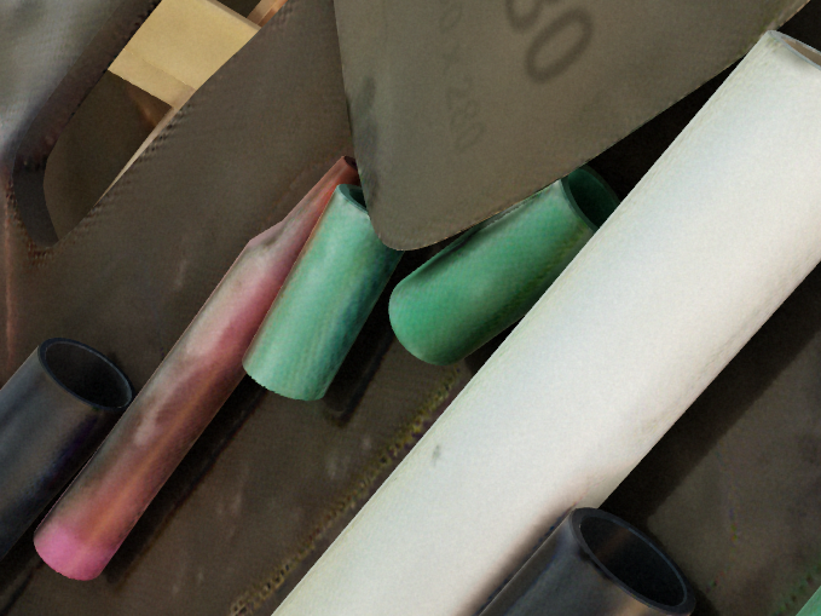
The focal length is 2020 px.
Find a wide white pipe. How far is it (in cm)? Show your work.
Location: (530, 468)
Opposite edges: (531, 308), (670, 427)
Span in pixels = √((670 − 531)² + (427 − 308)²) = 183 px
Real span ≈ 3.3 cm
Depth = focal length × real span / span in pixels = 2020 × 3.3 / 183 = 36.4 cm
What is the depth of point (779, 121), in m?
0.340
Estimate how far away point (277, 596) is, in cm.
43.6
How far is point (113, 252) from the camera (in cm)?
49.9
